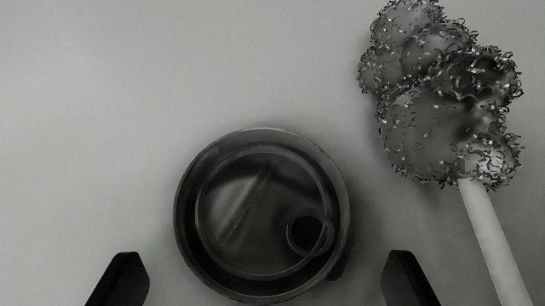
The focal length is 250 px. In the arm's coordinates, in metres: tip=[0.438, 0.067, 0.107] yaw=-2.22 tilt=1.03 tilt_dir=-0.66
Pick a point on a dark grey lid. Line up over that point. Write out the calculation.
Dark grey lid: at (269, 219)
Going straight down, the gripper lands at: (265, 240)
Gap right in the image ≈ 0.001 m
Gap up in the image ≈ 0.010 m
Image right, in the arm's axes = (cos(yaw), sin(yaw)) = (cos(-2.22), sin(-2.22)) = (-0.605, -0.797)
Image up, in the arm's axes = (-sin(yaw), cos(yaw)) = (0.797, -0.605)
Move = gap right * image right + gap up * image up = 0.001 * (-0.605, -0.797) + 0.010 * (0.797, -0.605) = (0.007, -0.007) m
Goal = tip + move = (0.438, 0.067) + (0.007, -0.007) = (0.445, 0.060) m
Length of the move = sqrt(0.007^2 + (-0.007)^2) = 0.010 m
Lined up already (within 0.02 m)? 0.010 < 0.02, so yes
